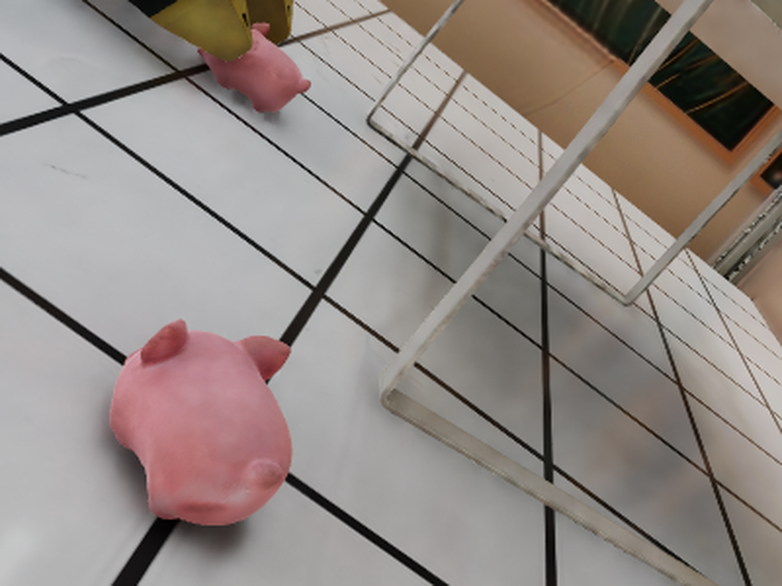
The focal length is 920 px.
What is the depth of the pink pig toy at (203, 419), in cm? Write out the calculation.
Physical size ≈ 3.8 cm
Endpoints: (188, 521), (216, 334)
Apparent size = √((216 − 188)² + (521 − 334)²) = 189 px
Distance from the camera = focal length × physical size / apparent size = 920 × 3.8 / 189 = 18.5 cm
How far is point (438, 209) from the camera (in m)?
0.48
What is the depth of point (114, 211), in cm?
26.4
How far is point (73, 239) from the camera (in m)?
0.24
